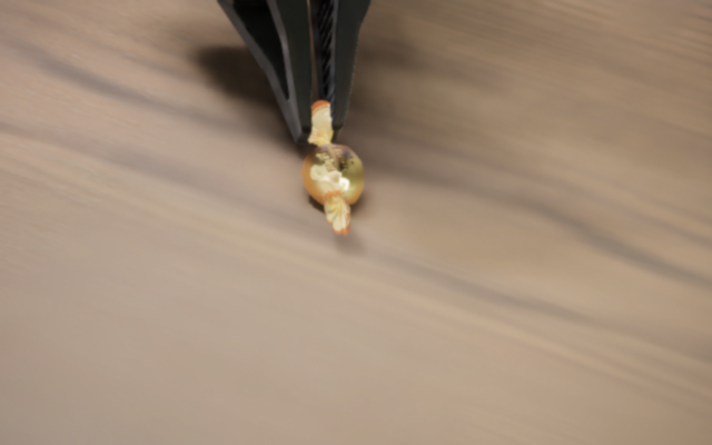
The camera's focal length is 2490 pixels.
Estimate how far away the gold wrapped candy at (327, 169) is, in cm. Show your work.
Physical span ≈ 2.0 cm
Endpoints: (303, 183), (355, 155)
Span in the image = √((355 - 303)² + (183 - 155)²) = 59 px
Depth = focal length × physical span / span in the image = 2490 × 2.0 / 59 = 84.4 cm
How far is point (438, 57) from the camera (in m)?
0.939
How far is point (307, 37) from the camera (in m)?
0.851
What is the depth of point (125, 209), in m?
0.826
